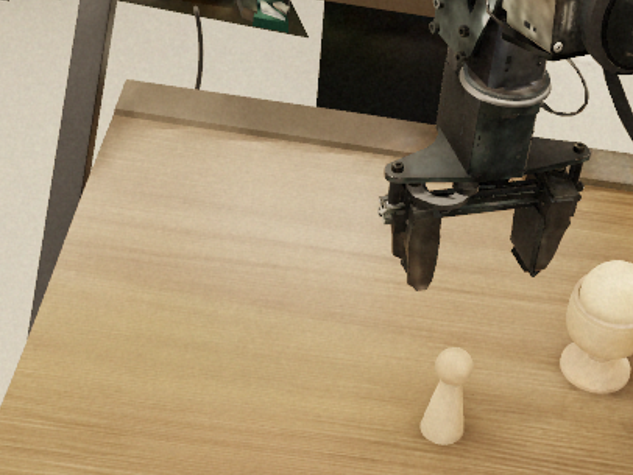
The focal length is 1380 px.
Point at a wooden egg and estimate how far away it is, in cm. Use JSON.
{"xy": [601, 292], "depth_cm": 76.0}
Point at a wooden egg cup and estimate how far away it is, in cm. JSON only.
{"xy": [587, 368], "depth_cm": 80.4}
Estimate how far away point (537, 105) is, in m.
0.61
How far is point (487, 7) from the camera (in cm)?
56.0
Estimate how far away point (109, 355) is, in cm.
77.4
